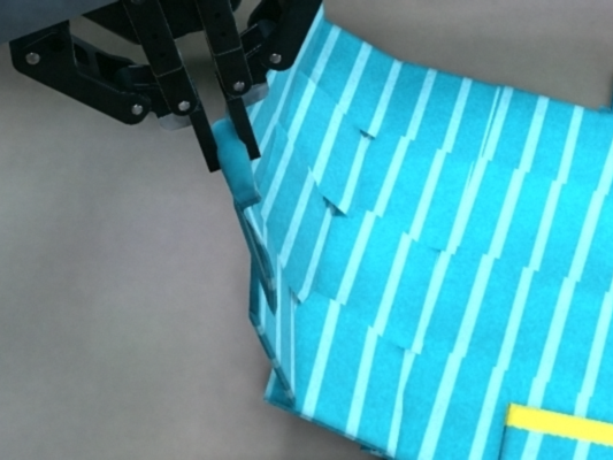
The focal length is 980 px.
So how far away from us is the point at (473, 288) in this picture? Measure in centimetres. Answer in JSON.
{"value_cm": 61.0}
So how far away from us is the point at (441, 423) in this picture? Measure in centimetres. Answer in JSON.
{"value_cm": 55.2}
So how far away from us is the point at (343, 106) in this picture? Measure in centimetres. Answer in JSON.
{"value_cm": 67.7}
So how far away from us is the point at (270, 206) in this picture? Measure in centimetres. Answer in JSON.
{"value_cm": 56.1}
So how far away from us is the point at (451, 239) in this picture? Measure in centimetres. Answer in JSON.
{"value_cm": 62.8}
